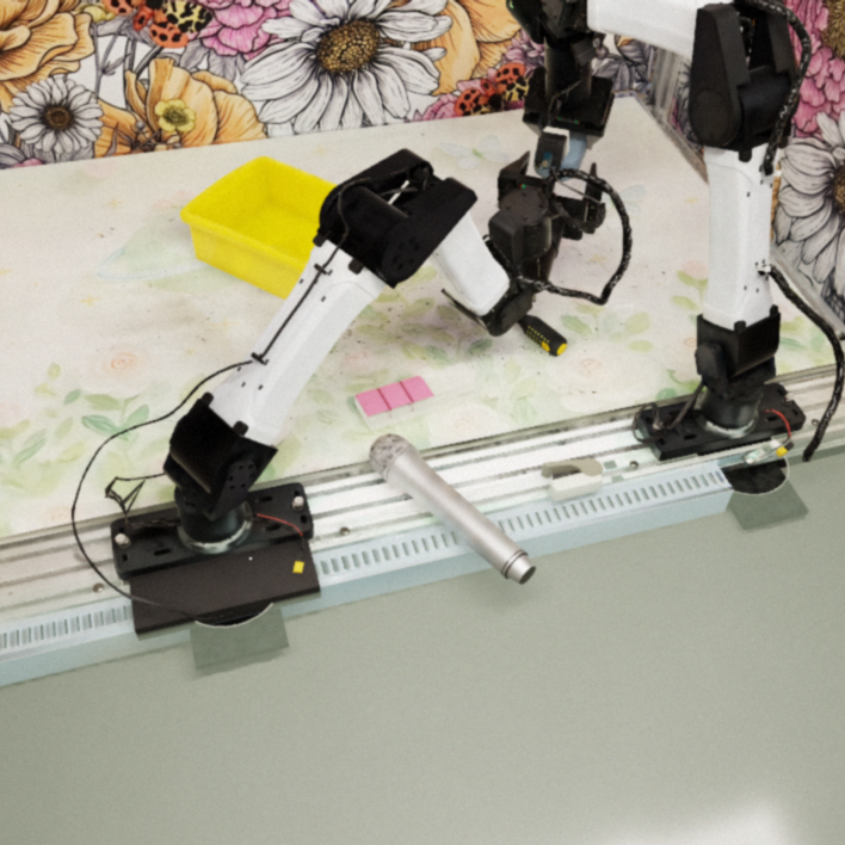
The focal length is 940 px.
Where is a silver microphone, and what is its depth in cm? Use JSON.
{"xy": [390, 452], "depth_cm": 103.6}
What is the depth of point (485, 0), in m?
1.486
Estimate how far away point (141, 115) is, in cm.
144.9
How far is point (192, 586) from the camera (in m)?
0.947
